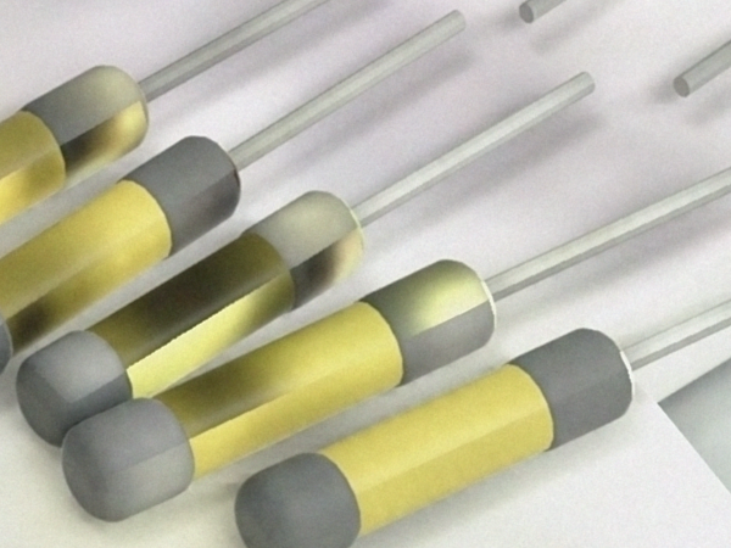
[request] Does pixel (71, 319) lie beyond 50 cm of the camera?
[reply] Yes
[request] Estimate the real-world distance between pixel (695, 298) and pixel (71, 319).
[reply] I'd say 10.5 cm.
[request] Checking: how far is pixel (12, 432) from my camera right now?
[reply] The depth is 79.7 cm.
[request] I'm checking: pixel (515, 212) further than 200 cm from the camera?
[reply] No
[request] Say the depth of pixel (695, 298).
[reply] Around 83.9 cm.
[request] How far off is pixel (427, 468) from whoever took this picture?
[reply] Roughly 78.1 cm from the viewpoint.
